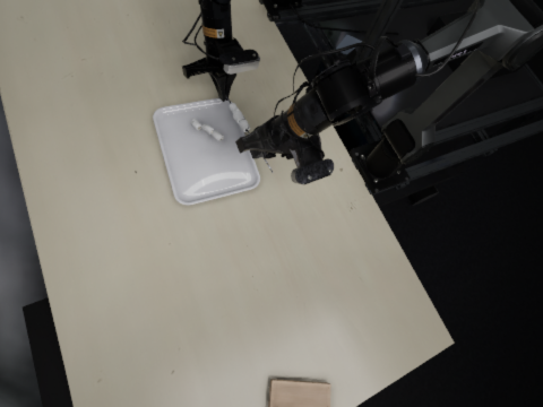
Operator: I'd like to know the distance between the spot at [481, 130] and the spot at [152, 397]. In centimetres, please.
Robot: 108.3
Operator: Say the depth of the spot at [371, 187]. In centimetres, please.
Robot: 76.5
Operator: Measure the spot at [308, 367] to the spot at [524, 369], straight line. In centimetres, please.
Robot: 143.7
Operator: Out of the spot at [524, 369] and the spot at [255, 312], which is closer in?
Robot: spot at [255, 312]
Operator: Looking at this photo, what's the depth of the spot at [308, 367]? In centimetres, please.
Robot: 61.3
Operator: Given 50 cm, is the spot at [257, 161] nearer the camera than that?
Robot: no
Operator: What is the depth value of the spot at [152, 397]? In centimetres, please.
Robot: 56.1
